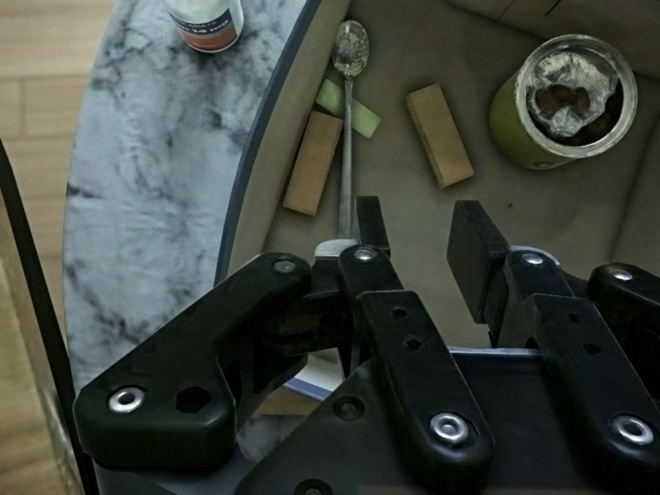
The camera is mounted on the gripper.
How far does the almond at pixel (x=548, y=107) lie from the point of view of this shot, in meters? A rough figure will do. About 0.39 m
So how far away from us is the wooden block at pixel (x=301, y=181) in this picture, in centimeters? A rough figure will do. About 41 cm
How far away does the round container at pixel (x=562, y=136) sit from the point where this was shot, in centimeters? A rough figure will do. About 40 cm
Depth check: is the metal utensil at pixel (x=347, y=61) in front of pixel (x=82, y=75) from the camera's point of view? Yes
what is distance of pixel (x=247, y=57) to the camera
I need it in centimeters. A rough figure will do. About 43 cm
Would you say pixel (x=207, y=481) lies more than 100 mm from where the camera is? No
